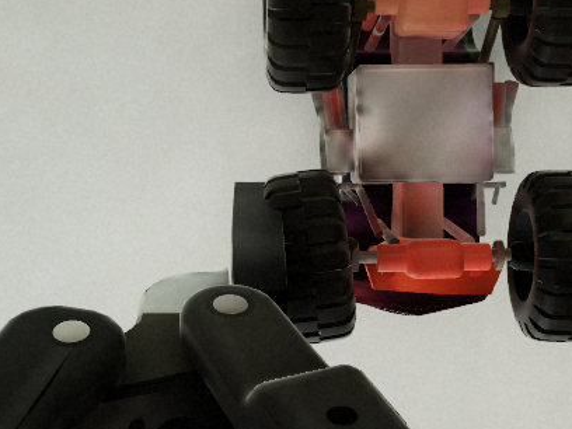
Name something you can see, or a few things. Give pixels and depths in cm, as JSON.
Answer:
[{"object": "toy car", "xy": [365, 243], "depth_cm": 18.6}]

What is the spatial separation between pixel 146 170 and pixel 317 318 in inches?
2.97

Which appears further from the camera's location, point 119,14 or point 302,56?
point 119,14

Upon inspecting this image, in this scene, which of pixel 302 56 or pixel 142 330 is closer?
pixel 142 330

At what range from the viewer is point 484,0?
16.0 cm

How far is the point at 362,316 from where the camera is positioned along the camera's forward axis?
0.23 metres

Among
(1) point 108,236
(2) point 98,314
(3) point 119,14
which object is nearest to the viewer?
(2) point 98,314

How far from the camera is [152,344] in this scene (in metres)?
0.12

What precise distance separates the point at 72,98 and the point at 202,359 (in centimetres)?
10.7

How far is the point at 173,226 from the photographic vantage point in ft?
0.72

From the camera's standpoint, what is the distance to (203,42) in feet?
0.66

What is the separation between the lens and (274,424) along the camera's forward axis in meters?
0.09

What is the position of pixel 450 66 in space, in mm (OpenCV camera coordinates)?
(27, -24, 168)

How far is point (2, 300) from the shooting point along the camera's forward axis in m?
0.23

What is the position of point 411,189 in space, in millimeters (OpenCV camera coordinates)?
(21, -4, 170)

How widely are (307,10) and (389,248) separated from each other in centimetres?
3.9

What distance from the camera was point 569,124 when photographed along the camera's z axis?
213 mm

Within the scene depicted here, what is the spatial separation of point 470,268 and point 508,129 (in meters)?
0.03
